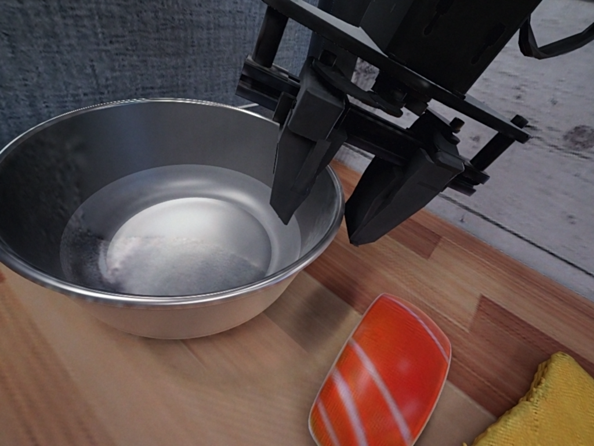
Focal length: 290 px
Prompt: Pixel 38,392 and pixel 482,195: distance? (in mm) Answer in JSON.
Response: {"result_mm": 221}

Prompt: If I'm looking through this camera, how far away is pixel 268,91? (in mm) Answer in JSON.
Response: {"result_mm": 91}

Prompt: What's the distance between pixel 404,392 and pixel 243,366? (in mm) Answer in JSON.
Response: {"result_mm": 55}

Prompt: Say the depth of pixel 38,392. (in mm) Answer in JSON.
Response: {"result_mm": 87}

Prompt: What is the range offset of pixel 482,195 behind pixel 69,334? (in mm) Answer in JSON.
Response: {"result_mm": 75}

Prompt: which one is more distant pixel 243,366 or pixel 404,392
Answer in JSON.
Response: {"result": "pixel 243,366"}

